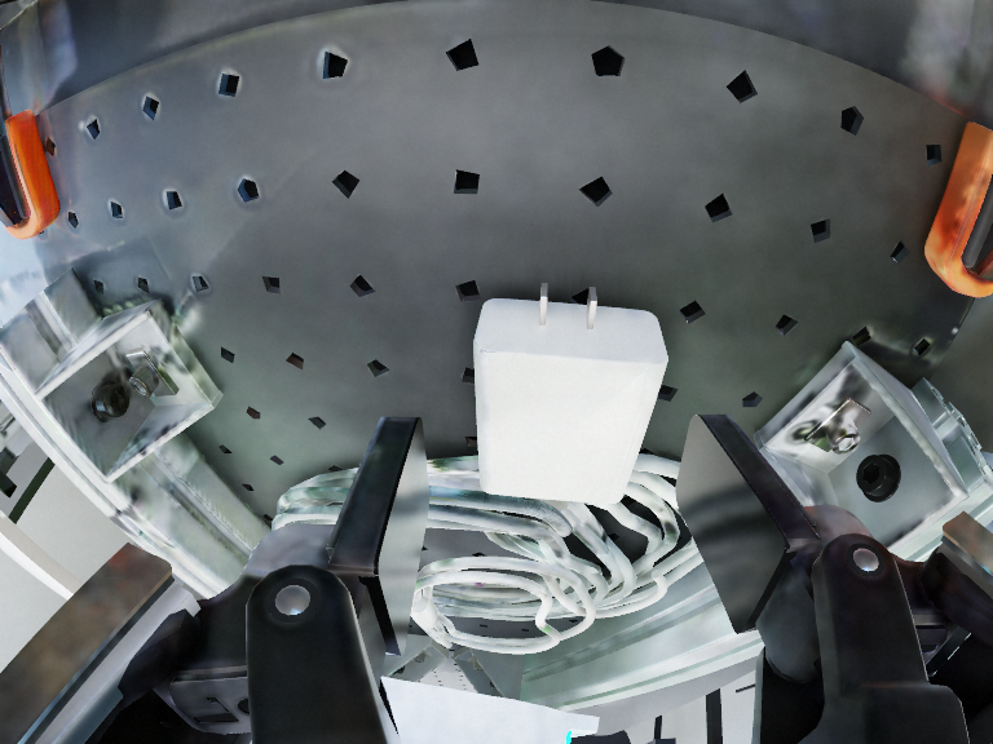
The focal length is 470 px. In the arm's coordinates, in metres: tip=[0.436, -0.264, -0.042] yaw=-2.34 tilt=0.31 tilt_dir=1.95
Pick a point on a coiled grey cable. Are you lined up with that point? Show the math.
Coiled grey cable: at (561, 574)
Going straight down, the gripper lands at: (558, 418)
Error right in the image ≈ 0.007 m
Error up in the image ≈ -0.062 m
Image right, in the arm's axes = (cos(yaw), sin(yaw)) = (cos(-2.34), sin(-2.34)) = (-0.696, -0.718)
Image up, in the arm's axes = (-sin(yaw), cos(yaw)) = (0.718, -0.696)
Move = error right × image right + error up × image up = 0.007 × (-0.696, -0.718) + (-0.062) × (0.718, -0.696) = (-0.049, 0.038) m
New position = tip + move = (0.436, -0.264) + (-0.049, 0.038) = (0.387, -0.226) m
Distance to move = √((-0.049)² + 0.038²) = 0.062 m
Lined up (within 0.02 m)? 0.062 ≥ 0.02, so no
